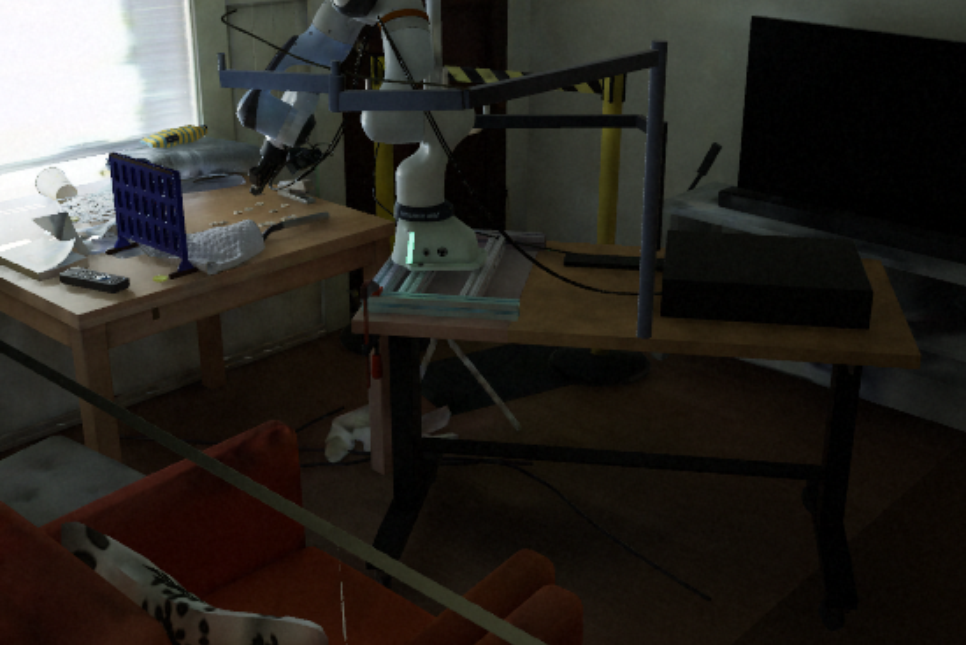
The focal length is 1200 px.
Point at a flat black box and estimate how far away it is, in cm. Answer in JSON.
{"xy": [757, 287], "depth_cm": 257.6}
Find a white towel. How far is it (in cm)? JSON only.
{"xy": [229, 245], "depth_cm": 287.9}
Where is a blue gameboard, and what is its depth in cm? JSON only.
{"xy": [137, 192], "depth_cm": 278.4}
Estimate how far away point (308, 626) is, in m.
1.478
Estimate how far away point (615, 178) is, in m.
3.863
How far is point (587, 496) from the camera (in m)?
3.324
